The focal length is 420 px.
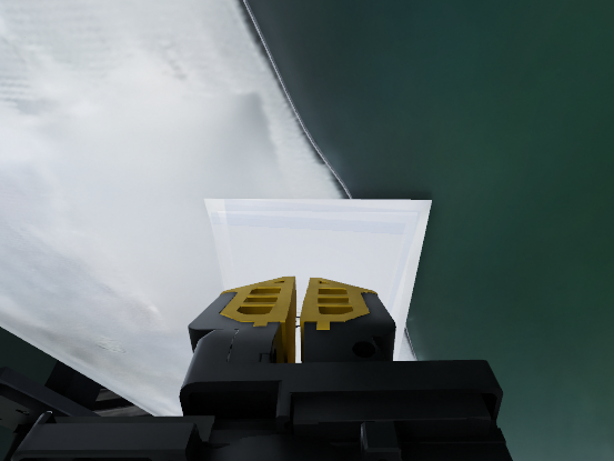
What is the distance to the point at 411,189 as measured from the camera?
221 millimetres

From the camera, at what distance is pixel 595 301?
0.281 m

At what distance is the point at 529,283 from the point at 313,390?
0.768ft

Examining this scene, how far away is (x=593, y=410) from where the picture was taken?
15.97 inches

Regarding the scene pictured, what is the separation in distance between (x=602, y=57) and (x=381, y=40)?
0.300ft

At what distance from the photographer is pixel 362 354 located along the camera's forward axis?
0.363ft

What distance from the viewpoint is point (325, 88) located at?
183mm

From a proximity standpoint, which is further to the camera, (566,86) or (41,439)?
(566,86)

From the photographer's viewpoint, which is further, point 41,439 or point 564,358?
point 564,358

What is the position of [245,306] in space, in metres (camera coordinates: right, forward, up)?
(-0.019, 0.134, -0.024)

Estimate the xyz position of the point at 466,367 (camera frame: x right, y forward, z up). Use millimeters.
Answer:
(36, 93, -31)

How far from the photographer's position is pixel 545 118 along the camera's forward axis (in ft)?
0.611

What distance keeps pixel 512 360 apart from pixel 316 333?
0.300 meters

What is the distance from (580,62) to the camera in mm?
167

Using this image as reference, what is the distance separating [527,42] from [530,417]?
40.0 centimetres

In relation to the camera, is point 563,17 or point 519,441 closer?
point 563,17

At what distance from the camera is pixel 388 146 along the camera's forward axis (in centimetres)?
20.3
